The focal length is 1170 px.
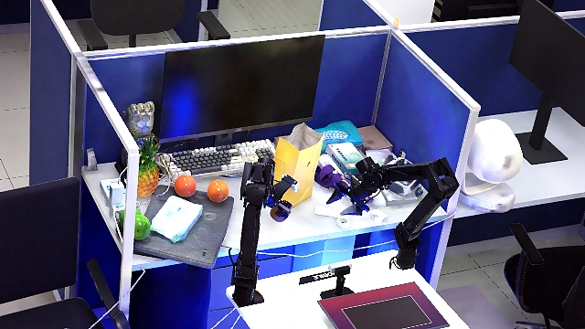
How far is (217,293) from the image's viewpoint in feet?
14.293

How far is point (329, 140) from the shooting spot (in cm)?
446.6

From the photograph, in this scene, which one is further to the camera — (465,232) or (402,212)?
(465,232)

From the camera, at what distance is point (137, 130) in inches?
162.16

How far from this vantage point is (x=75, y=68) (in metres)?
3.994

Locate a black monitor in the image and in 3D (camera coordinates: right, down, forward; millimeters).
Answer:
(239, 101), at (-187, -223, 4177)

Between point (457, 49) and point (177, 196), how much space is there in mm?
1330

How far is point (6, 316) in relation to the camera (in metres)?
3.940

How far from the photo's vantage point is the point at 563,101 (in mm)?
4499

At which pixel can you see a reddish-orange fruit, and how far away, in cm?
[187, 186], 406.4 cm

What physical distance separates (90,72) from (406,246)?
1.199 meters

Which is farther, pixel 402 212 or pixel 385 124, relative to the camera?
pixel 385 124

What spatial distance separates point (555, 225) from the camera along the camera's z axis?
5.516m

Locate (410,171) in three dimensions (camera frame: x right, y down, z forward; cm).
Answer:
(38.1, 2.2, 376.7)

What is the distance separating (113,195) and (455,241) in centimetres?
189.6

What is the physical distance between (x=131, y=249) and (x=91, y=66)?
69.5cm

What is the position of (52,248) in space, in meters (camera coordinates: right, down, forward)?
(-0.802, 0.280, 3.917)

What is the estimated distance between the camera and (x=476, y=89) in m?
4.829

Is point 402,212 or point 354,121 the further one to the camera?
point 354,121
